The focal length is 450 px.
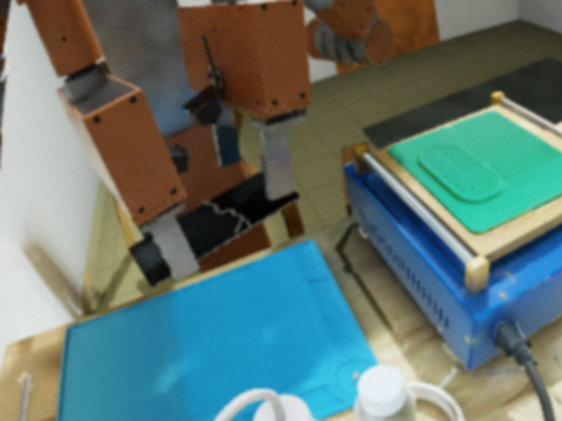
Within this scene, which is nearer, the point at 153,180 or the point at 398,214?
the point at 153,180

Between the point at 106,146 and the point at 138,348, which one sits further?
the point at 138,348

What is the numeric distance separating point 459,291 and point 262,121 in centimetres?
22.3

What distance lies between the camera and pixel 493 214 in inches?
15.45

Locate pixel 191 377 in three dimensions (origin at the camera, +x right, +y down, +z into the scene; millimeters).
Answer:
(-101, 191, 486)

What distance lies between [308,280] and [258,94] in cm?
29.3

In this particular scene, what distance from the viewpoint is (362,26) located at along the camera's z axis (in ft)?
1.62

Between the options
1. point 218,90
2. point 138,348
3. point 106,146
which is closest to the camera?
point 106,146

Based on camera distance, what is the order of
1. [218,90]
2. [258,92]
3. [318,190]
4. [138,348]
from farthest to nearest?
[318,190] → [138,348] → [218,90] → [258,92]

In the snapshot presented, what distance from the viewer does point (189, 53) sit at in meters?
0.42

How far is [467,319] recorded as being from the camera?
1.178ft

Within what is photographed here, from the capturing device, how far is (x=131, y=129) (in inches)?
11.08

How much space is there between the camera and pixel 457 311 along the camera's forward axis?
375 millimetres

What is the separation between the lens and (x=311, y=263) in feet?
1.92

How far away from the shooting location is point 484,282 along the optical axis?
0.36 m

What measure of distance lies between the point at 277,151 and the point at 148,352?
316mm

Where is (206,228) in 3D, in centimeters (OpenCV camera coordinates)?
(-7.2, 1.7, 43.3)

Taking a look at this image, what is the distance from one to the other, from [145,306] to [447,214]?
414mm

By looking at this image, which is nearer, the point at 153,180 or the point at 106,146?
the point at 106,146

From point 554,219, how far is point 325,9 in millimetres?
324

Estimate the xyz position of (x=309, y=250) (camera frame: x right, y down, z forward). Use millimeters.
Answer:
(39, 54, 607)

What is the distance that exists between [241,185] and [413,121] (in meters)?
1.97

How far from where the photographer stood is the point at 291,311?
0.53 m
